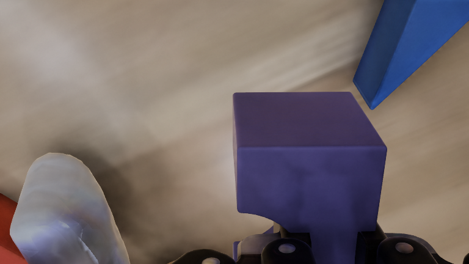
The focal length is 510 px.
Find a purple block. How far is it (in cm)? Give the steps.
Location: (279, 165)
Endpoints: (235, 177), (383, 177)
Apparent span = 383 − 235 = 148 px
True span ≈ 3.7 cm
Distance = focal length × true span / apparent span = 510 × 3.7 / 148 = 12.8 cm
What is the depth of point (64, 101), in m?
0.281
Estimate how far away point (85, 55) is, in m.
0.269
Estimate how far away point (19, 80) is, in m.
0.274
